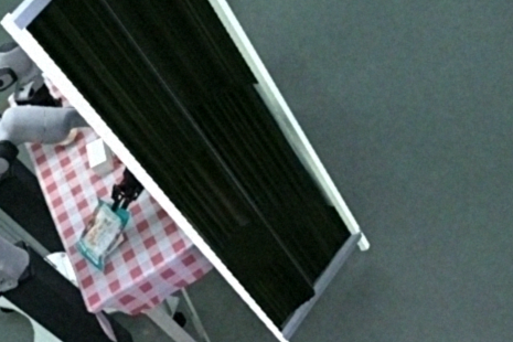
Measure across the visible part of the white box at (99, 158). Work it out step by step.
Real size ≈ 13.0 cm
Edge pixels: (96, 140), (103, 174)
Size in the image = √((103 − 96)² + (174 − 140)²) = 35 px
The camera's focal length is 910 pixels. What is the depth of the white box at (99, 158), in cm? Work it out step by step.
Distance = focal length × real size ÷ size in the image = 910 × 13.0 ÷ 35 = 338.0 cm
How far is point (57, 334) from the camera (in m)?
3.37
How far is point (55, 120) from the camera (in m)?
2.69
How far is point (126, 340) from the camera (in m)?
3.65
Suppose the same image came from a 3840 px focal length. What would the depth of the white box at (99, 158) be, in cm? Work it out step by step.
Distance = focal length × real size ÷ size in the image = 3840 × 13.0 ÷ 35 = 1426.3 cm
